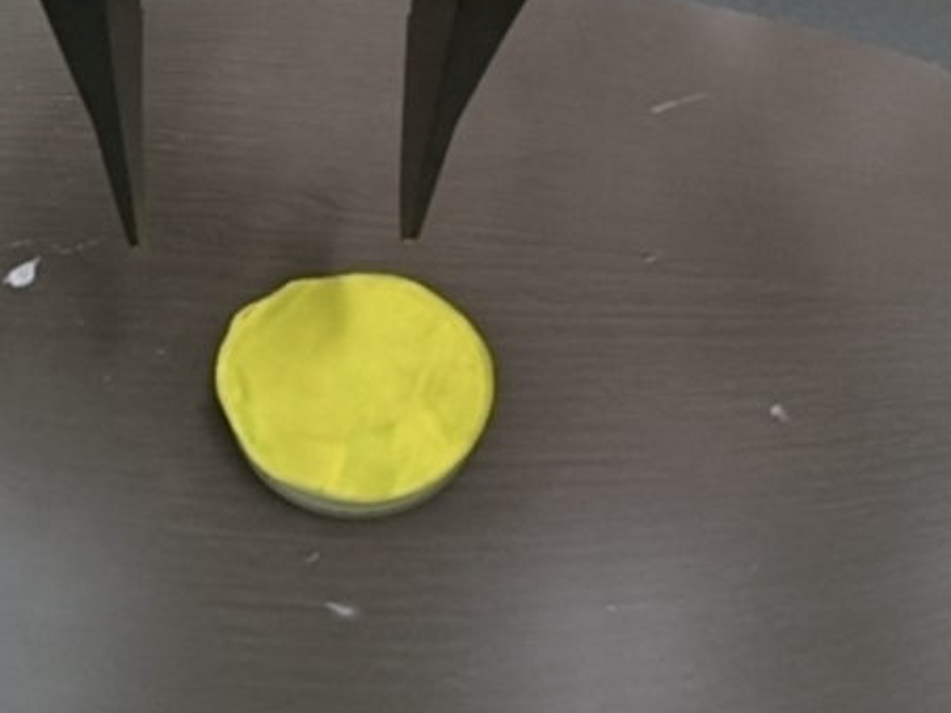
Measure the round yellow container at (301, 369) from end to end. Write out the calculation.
Actual size ~ 9.0 cm
Edge pixels: (218, 396), (491, 396)
Size in the image = 491 - 218 = 273 px
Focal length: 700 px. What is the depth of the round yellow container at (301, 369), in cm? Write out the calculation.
Distance = focal length * actual size / size in the image = 700 * 9.0 / 273 = 23.1 cm
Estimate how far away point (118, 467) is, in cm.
20.7
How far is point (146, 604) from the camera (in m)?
0.179
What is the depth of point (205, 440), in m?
0.221
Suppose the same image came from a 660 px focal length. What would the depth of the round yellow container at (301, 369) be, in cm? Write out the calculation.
Distance = focal length * actual size / size in the image = 660 * 9.0 / 273 = 21.8 cm
